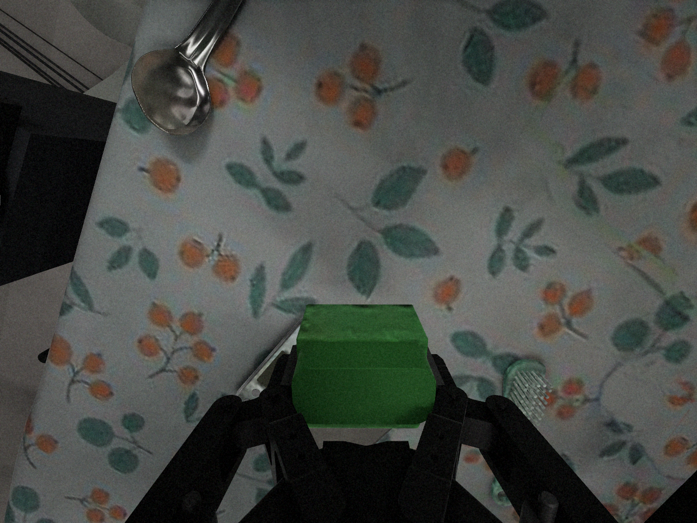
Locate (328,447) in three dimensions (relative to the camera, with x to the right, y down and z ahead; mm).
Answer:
(-7, 66, 113)

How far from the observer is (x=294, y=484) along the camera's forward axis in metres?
0.090

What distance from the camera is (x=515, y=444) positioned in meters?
0.113

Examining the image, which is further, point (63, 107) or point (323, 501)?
point (63, 107)

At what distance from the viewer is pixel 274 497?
3.76 inches

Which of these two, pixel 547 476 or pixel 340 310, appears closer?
pixel 547 476

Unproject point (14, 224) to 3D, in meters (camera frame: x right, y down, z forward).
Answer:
(-0.268, -0.030, 0.256)

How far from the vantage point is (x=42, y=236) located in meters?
0.288

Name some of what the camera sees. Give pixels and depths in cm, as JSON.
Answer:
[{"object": "silver spoon", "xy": [170, 96], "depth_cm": 20.4}, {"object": "light green brush", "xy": [521, 377], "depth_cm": 26.4}, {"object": "green toy block", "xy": [344, 342], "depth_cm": 14.7}]

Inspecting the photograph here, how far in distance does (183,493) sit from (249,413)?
0.039m

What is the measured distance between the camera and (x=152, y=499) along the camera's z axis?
0.307ft

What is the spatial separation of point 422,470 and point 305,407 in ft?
0.183

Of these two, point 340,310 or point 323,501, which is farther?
point 340,310

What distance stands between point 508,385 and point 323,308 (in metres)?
0.201

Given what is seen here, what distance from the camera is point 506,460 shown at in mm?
128

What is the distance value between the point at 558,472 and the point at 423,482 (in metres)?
0.047

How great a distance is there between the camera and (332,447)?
0.372 ft

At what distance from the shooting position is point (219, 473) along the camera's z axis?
0.114 meters
